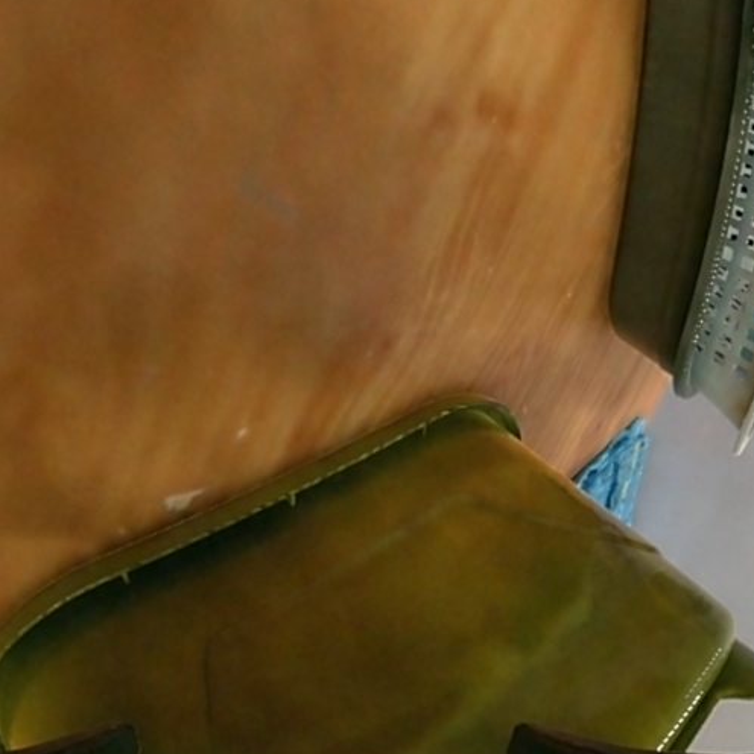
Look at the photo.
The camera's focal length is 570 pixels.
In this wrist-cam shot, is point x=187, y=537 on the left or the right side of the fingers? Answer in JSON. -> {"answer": "left"}
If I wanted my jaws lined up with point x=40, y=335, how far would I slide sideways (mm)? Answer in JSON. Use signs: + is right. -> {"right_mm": -65}
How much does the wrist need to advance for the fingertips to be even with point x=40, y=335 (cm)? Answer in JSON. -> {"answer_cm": 3.9}
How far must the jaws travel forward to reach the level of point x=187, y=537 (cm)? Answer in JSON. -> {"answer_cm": 6.4}
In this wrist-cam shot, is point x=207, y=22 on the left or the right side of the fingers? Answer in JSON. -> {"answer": "left"}
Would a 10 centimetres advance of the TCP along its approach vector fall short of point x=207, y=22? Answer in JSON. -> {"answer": false}
